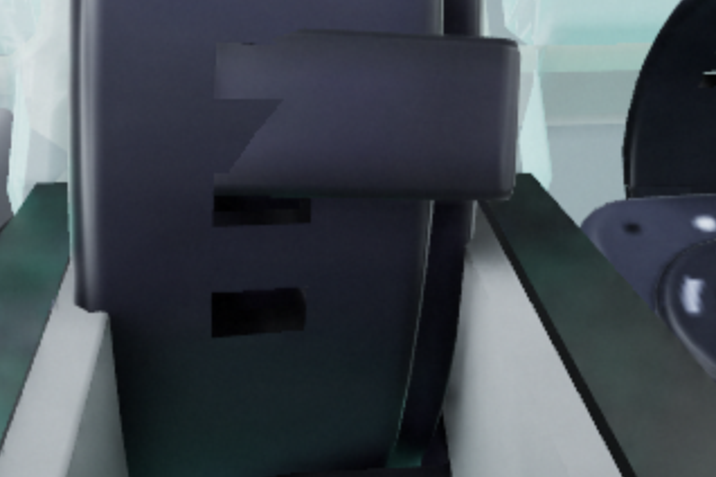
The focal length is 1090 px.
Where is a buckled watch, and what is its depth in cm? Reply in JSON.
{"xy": [365, 140], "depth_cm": 5.7}
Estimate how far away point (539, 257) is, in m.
0.06
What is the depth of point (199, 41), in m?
0.06
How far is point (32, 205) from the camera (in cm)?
7.0
